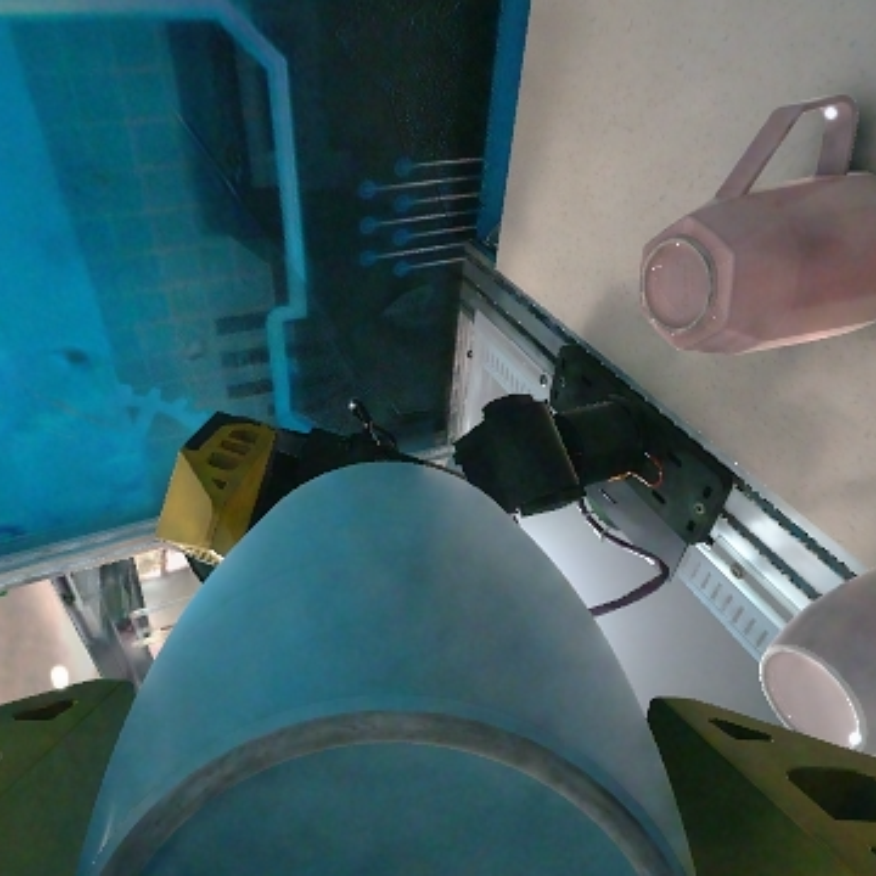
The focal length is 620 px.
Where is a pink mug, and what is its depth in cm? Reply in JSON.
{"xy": [757, 251], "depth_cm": 27.1}
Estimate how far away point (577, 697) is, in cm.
6.1
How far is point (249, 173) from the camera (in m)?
0.581
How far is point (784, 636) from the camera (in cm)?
30.6
